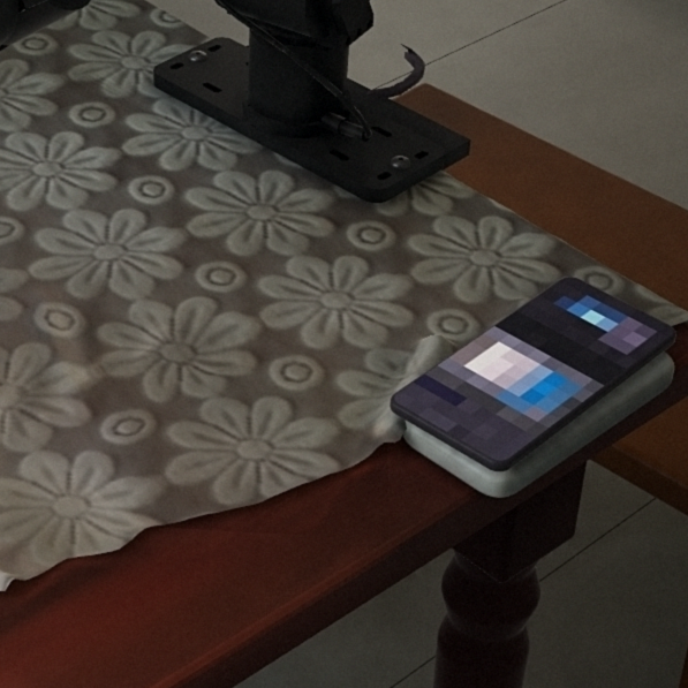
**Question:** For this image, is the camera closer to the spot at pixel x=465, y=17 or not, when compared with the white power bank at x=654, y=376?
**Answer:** nope

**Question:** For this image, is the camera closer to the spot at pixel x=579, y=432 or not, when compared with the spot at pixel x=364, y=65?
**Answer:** yep

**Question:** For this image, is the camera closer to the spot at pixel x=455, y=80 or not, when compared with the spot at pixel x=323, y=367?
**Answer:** nope

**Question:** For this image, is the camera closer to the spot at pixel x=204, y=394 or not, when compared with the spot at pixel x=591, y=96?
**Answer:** yep

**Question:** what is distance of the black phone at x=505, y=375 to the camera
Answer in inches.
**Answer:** 43.0 inches from the camera.

